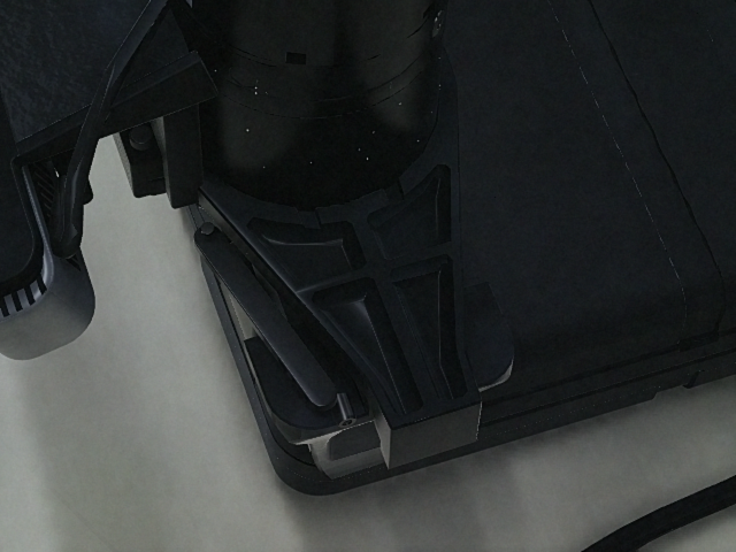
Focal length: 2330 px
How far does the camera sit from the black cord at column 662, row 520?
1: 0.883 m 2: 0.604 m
2
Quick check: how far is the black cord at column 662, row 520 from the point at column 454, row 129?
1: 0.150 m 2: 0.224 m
1
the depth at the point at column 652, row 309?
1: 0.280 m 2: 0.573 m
2
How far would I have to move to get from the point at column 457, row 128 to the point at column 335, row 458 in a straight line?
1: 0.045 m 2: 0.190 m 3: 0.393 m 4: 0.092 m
4
